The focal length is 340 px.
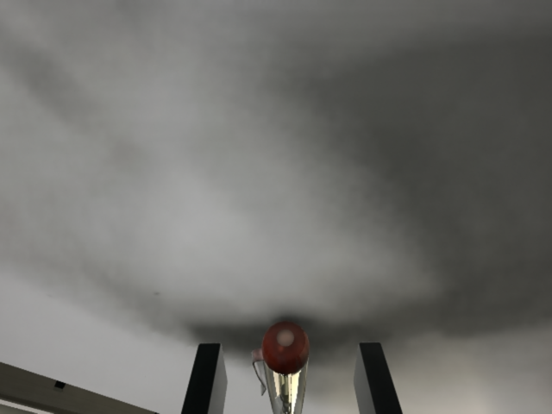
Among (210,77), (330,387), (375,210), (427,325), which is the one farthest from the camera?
(330,387)

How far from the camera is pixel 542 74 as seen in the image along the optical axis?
0.054m

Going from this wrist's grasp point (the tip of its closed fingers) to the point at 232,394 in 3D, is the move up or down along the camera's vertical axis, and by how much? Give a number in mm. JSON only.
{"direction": "down", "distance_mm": 41}

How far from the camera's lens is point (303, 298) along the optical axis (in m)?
0.104

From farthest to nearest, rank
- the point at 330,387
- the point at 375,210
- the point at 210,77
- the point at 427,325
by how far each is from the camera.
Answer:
1. the point at 330,387
2. the point at 427,325
3. the point at 375,210
4. the point at 210,77

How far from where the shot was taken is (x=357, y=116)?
0.061 metres

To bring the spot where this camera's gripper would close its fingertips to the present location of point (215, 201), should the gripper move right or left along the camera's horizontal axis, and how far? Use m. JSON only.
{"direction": "left", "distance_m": 0.019}

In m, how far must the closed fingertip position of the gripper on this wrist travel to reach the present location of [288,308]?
0.020

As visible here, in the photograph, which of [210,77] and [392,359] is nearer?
[210,77]

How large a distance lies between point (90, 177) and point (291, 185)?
0.140ft

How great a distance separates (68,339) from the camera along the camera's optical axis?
0.126 metres

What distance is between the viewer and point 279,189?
0.241 feet

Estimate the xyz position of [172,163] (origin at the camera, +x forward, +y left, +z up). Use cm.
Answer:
(7.0, 2.1, 0.9)

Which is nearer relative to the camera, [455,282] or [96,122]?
[96,122]

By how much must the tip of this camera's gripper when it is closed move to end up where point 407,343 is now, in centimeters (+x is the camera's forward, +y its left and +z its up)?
(0.9, -4.4, 0.0)

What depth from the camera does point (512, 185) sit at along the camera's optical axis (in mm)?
71

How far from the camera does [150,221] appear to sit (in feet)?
0.268

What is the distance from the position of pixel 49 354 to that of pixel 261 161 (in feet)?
0.422

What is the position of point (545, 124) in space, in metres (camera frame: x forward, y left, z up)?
(0.061, -0.050, 0.015)

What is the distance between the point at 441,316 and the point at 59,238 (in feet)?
0.379

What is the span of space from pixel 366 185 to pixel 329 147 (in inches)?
0.51

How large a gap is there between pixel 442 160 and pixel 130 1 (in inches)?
2.41

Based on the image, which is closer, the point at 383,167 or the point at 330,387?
the point at 383,167

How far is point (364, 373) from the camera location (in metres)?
0.100

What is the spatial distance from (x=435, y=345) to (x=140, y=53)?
132mm

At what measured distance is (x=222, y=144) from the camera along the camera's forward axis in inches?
2.60

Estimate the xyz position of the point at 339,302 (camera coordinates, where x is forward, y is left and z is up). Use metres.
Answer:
(0.105, -0.020, -0.030)
